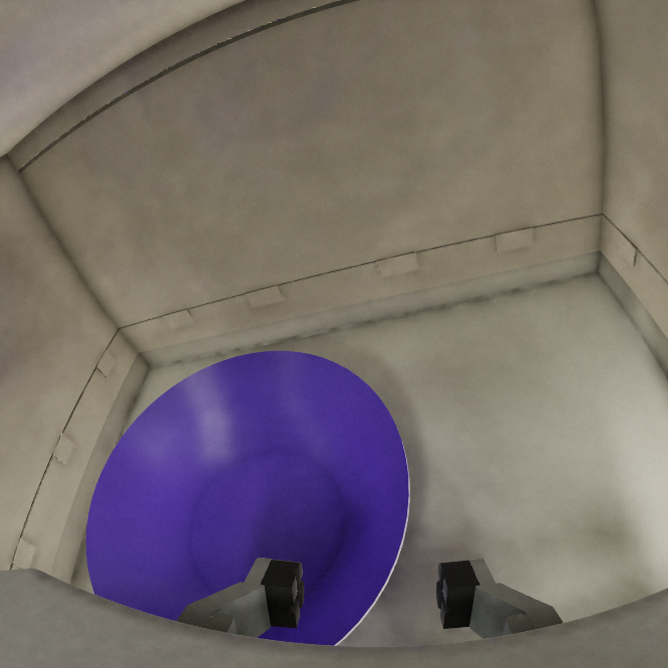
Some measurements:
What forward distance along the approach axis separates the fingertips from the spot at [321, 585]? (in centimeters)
5.9 cm

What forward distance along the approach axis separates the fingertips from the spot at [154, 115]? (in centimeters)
9.0 cm

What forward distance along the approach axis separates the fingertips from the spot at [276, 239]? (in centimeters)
16.0 cm

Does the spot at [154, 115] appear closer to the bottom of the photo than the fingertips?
No

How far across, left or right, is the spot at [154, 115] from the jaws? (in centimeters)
Left by 14.3 cm

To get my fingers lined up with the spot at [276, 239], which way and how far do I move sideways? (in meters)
Left by 0.069 m

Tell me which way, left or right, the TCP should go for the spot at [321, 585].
Left

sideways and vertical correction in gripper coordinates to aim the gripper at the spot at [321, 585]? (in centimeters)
Left by 2.6 cm, down by 5.0 cm

